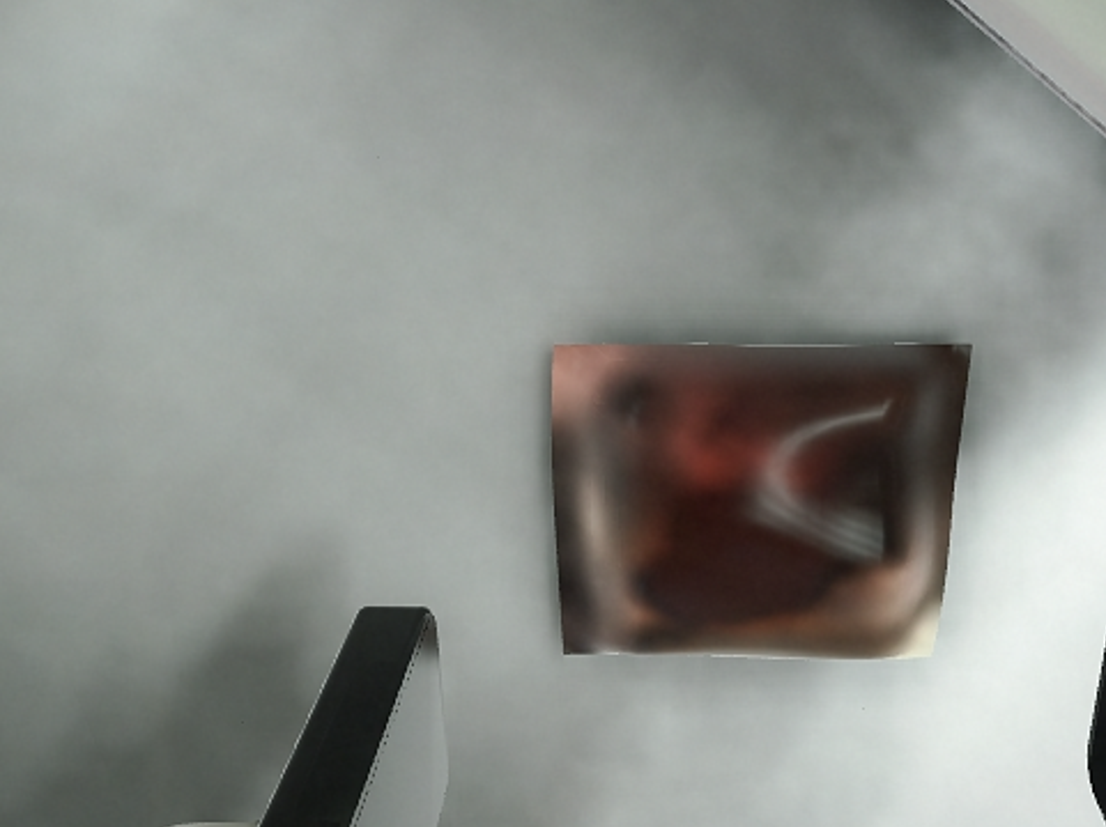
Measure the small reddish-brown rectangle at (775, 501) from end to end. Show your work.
Physical span ~ 5.6 cm
Endpoints: (554, 501), (954, 501)
Span in the image = 954 - 554 = 400 px
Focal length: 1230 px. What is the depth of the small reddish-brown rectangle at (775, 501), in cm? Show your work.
Depth = focal length * physical span / span in the image = 1230 * 5.6 / 400 = 17.2 cm
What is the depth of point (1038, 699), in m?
0.19
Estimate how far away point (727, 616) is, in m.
0.17
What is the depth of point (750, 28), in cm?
16.3
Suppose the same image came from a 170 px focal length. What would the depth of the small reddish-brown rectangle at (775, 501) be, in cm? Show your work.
Depth = focal length * physical span / span in the image = 170 * 5.6 / 400 = 2.4 cm
